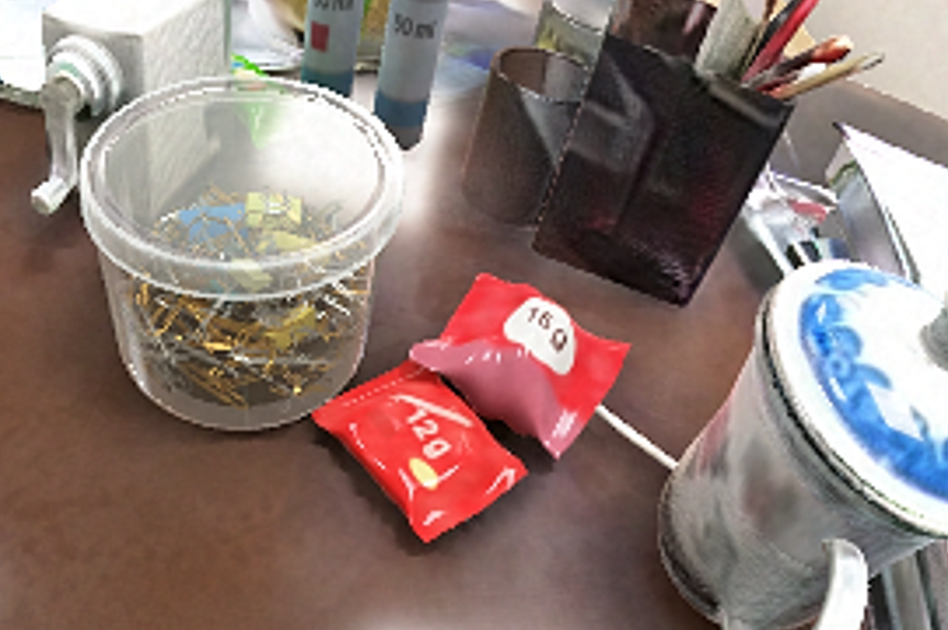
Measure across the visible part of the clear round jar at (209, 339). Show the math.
Physical size ≈ 8.1 cm
Edge pixels: (116, 339), (367, 339)
Apparent size = 367 − 116 = 251 px
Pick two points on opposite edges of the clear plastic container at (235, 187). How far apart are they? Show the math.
Physical size ≈ 9.3 cm
Edge pixels: (81, 187), (404, 187)
Apparent size = 404 − 81 = 323 px
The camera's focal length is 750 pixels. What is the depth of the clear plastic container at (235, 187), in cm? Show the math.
Distance = focal length × physical size / apparent size = 750 × 9.3 / 323 = 21.6 cm
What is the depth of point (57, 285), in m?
0.27
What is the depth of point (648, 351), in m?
0.30
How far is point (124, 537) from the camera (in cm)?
20.7
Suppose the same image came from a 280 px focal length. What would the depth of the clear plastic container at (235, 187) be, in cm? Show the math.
Distance = focal length × physical size / apparent size = 280 × 9.3 / 323 = 8.1 cm
